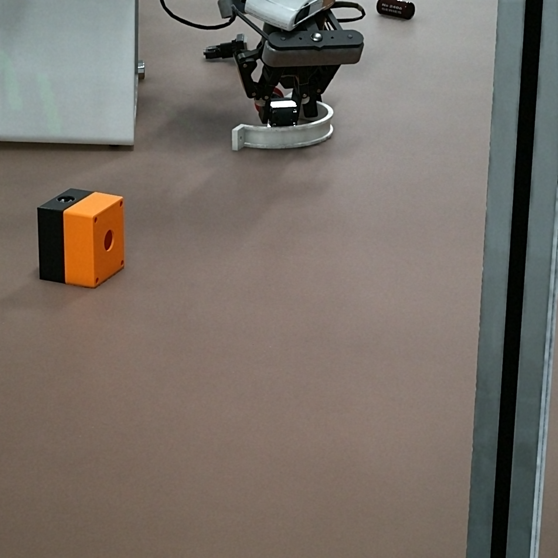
Q: Based on this photo, what's the distance between the black push switch @ (221, 52) and the white pipe clamp @ (280, 138)? I need it in meters.
A: 0.44 metres
Q: how far away is the orange button box @ (75, 249) from the spot at pixel (195, 546)
I need it in meters.
A: The distance is about 0.55 metres.
Q: What's the distance from my viewpoint to the black push switch @ (221, 52)? I need it in meters.
A: Looks like 2.71 metres.
